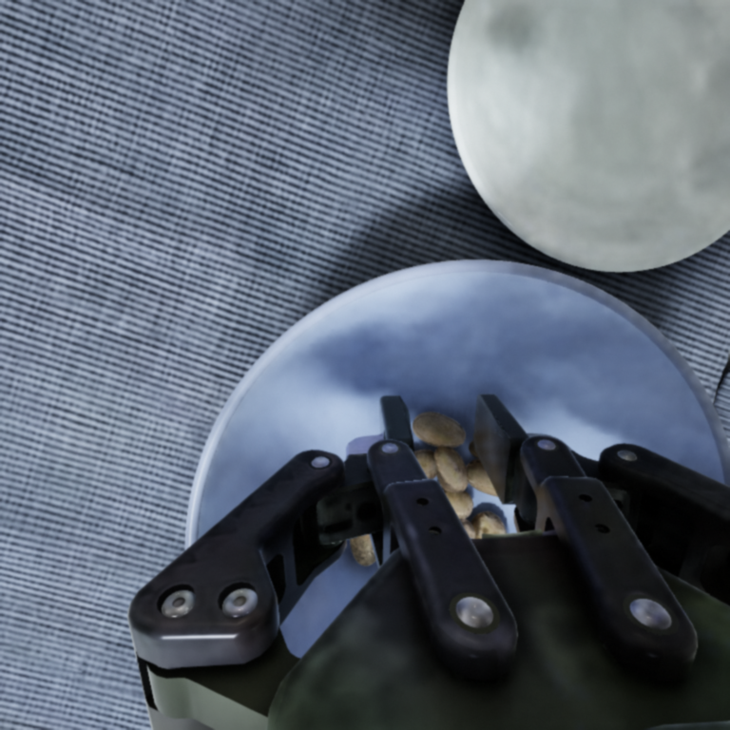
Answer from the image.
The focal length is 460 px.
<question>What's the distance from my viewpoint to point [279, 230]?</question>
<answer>0.184 meters</answer>
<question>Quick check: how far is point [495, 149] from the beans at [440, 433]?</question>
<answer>0.113 meters</answer>
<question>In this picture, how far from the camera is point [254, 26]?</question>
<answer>0.178 meters</answer>
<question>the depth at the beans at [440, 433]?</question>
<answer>0.180 meters</answer>
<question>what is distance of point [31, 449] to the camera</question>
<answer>0.184 meters</answer>
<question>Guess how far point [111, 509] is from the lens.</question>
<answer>0.188 meters</answer>
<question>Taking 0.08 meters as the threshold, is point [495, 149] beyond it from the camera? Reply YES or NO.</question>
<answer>YES</answer>
